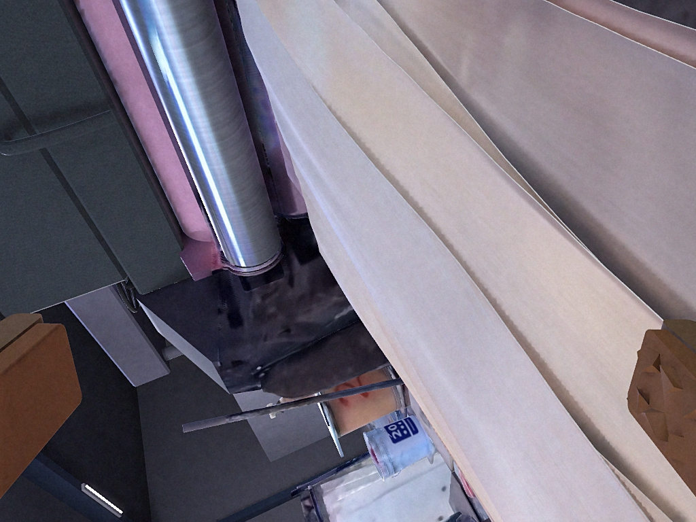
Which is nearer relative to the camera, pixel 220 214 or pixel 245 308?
pixel 220 214

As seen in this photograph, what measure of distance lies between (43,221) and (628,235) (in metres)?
1.59

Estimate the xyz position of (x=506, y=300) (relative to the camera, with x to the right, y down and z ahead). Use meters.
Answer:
(0.131, 0.033, 0.402)

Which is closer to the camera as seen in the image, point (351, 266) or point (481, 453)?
point (481, 453)

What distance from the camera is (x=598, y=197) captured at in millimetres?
280

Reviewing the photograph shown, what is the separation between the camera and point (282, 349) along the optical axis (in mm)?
1634

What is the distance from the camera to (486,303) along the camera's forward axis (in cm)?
42.5

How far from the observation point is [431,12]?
1.269 ft

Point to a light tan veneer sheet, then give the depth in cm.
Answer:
(648, 511), 31.8 cm

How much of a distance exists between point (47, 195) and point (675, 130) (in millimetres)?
1566

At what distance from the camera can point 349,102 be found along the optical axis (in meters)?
0.55

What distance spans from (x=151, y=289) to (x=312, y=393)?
685mm

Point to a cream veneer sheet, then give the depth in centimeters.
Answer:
(497, 397), 47.4 centimeters

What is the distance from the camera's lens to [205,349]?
5.098 feet

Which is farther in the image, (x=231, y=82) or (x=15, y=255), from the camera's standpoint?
(x=15, y=255)

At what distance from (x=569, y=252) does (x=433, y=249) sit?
18.9 cm

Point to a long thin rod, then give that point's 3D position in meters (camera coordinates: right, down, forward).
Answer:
[293,405], at (-0.185, 0.489, 1.645)

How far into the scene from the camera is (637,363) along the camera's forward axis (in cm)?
6.2

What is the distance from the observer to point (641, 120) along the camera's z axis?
22.5cm

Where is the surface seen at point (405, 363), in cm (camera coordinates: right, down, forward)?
(10.6, 18.9, 90.0)
